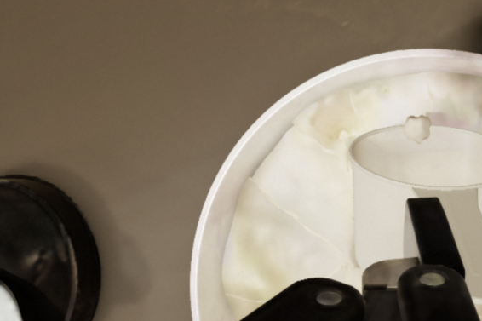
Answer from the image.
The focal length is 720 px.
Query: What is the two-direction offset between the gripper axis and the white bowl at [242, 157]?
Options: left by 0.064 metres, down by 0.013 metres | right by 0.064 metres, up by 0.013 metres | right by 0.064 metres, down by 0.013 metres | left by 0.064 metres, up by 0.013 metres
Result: left by 0.064 metres, down by 0.013 metres
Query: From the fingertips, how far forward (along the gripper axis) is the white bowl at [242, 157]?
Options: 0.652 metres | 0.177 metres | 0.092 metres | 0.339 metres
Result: 0.092 metres
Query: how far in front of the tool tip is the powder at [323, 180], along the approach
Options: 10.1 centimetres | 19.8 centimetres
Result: 10.1 centimetres
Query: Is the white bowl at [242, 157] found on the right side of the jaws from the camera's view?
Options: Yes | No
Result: No
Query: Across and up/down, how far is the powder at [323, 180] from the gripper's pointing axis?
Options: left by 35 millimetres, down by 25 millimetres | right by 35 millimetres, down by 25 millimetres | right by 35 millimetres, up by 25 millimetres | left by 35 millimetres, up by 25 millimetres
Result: left by 35 millimetres, down by 25 millimetres
